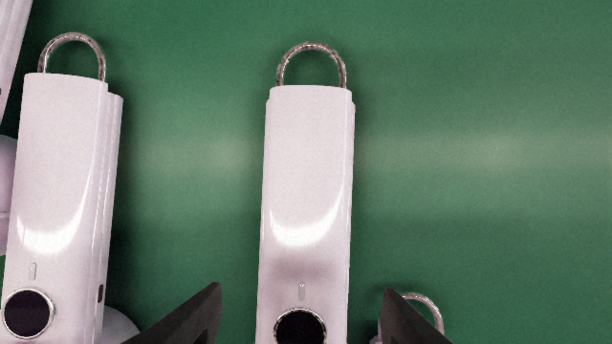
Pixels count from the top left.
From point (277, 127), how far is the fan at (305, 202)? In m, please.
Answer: Approximately 0.033 meters.
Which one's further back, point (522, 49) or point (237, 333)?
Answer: Point (237, 333).
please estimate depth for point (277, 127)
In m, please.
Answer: Approximately 0.125 meters.
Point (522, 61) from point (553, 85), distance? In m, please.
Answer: Approximately 0.019 meters.
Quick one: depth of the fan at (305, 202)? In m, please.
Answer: Approximately 0.121 meters.
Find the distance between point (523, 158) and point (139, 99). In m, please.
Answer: Approximately 0.193 meters.
